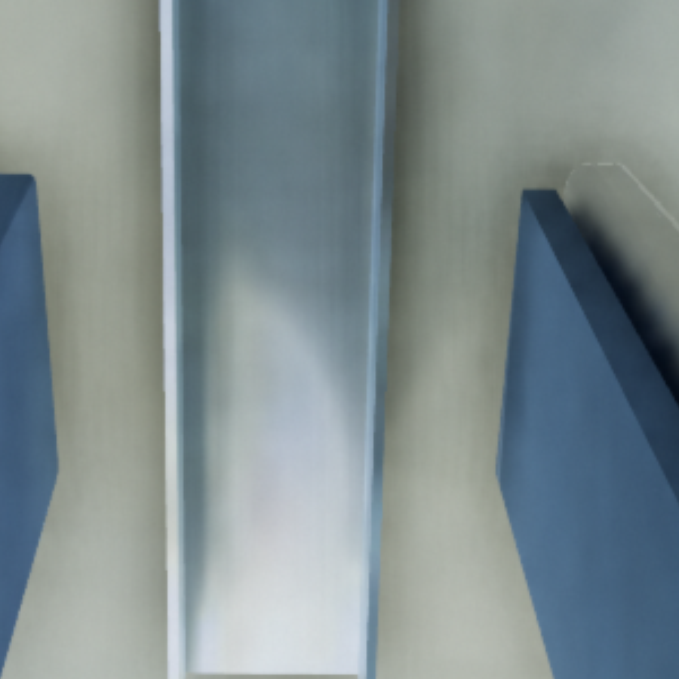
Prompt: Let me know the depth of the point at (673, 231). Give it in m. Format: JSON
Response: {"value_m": 0.07}

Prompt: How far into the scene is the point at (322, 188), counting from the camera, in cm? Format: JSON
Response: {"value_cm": 7}

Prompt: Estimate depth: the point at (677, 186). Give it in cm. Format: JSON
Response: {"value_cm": 9}

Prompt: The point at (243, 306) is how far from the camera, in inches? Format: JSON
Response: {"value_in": 3}

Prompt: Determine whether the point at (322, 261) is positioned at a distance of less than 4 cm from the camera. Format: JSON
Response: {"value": false}

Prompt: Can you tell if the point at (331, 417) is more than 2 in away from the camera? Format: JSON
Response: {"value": true}

